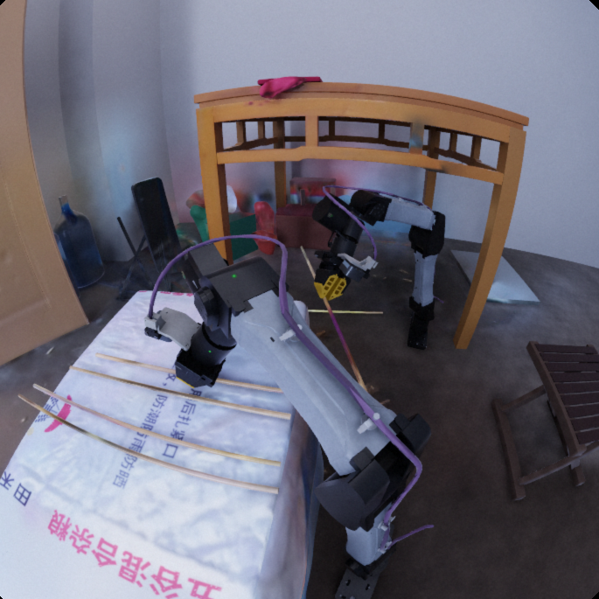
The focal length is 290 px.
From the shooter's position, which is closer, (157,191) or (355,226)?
(355,226)

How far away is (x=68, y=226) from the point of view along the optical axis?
1155mm

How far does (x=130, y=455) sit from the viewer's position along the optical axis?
0.33 metres

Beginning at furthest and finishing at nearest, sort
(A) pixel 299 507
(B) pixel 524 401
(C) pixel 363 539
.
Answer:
1. (B) pixel 524 401
2. (A) pixel 299 507
3. (C) pixel 363 539

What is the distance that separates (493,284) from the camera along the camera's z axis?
125.4cm

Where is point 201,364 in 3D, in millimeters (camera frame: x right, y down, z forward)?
(-141, 93, 393)

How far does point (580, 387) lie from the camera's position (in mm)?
425

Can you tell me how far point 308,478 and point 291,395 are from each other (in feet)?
0.74

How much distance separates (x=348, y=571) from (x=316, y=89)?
41.97 inches

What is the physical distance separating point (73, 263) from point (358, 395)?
167.9 cm

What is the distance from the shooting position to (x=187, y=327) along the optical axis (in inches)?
16.04

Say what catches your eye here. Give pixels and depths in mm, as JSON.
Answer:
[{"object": "thin stick", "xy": [128, 382], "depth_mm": 439}, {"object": "folding stool", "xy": [573, 426], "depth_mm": 356}]

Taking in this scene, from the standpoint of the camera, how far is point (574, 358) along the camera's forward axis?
0.50m

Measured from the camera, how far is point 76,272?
1.28 m

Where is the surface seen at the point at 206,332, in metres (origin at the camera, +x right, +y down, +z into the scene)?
(-0.121, 0.043, 0.362)

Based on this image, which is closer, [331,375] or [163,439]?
[331,375]

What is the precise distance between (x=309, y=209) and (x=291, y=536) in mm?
1550

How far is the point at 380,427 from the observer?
208mm
